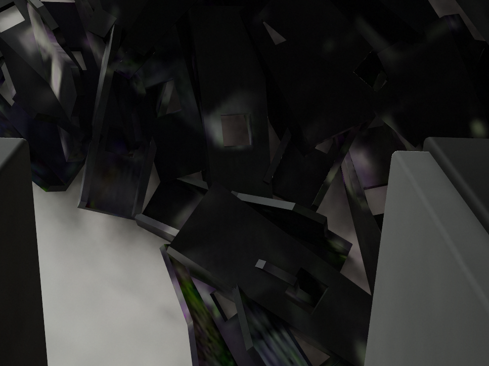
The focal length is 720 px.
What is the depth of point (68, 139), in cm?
16.1
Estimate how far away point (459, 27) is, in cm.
14.6
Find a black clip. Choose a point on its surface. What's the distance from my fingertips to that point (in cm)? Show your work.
Where the fingertips would meet: pixel (207, 274), depth ≈ 6.8 cm
Black clip: pixel (228, 91), depth ≈ 16.0 cm
Forward = object depth - fingertip depth = 16.0 - 6.8 = 9.2 cm
Right of the fingertips ≈ 0.3 cm
Down from the fingertips ≈ -3.2 cm
Straight-line distance = √(forward² + right² + down²) = √(9.2² + 0.3² + (-3.2)²) = 9.7 cm
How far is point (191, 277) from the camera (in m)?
0.159
